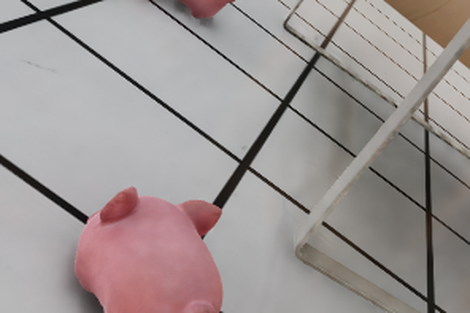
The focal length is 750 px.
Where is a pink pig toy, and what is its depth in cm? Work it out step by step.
Location: (134, 253)
Endpoints: (76, 260), (222, 282)
Size in pixels = √((222 - 76)² + (282 - 260)²) = 148 px
Real size ≈ 3.7 cm
Depth = focal length × real size / size in pixels = 750 × 3.7 / 148 = 18.8 cm
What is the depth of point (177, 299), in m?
0.173
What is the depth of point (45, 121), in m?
0.239
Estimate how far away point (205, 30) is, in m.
0.412
